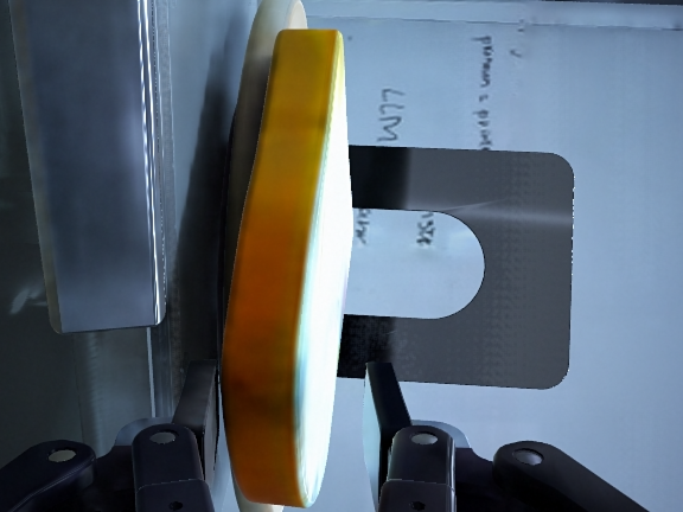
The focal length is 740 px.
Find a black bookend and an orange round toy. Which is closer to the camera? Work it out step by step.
Black bookend: at (523, 215), depth: about 37.0 cm
Orange round toy: at (291, 349), depth: about 17.7 cm
Compare the depths: 17.7 < 37.0
Closer to the camera: orange round toy
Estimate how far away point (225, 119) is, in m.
0.269
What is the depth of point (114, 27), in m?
0.112
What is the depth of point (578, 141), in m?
1.167
